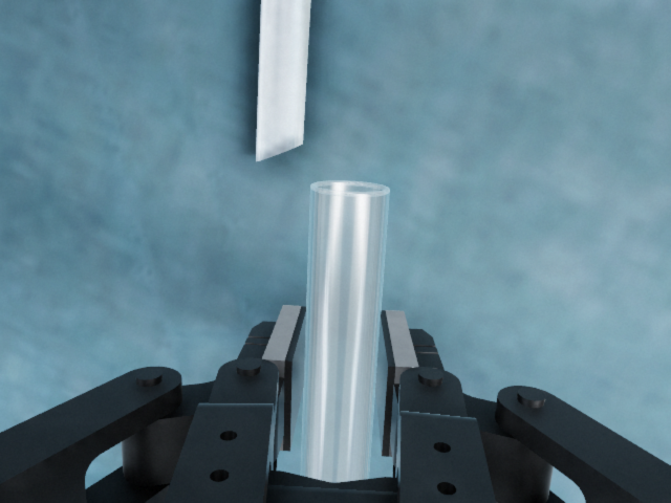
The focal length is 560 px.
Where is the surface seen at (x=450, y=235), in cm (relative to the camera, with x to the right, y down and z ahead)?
(3.5, -0.5, 17.0)

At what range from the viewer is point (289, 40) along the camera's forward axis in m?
0.14

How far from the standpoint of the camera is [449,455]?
0.08m

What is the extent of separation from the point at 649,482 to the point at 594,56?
0.12m

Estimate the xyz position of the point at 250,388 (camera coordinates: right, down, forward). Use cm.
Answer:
(-1.6, 2.6, 10.5)

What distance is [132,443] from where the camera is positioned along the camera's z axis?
0.339ft

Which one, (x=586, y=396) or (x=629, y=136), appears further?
(x=586, y=396)

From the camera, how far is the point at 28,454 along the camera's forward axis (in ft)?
0.27

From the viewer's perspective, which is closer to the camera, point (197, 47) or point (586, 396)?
point (197, 47)

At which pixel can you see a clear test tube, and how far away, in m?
[337,364], 0.142 m

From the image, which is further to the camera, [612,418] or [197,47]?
[612,418]

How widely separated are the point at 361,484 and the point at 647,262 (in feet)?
0.43

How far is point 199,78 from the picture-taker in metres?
0.16

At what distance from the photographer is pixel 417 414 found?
89 mm

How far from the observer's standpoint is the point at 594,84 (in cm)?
15.7

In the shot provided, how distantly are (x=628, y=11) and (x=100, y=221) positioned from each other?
0.538ft

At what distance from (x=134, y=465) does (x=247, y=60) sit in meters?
0.11

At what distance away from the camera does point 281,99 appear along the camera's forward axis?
14.7 cm
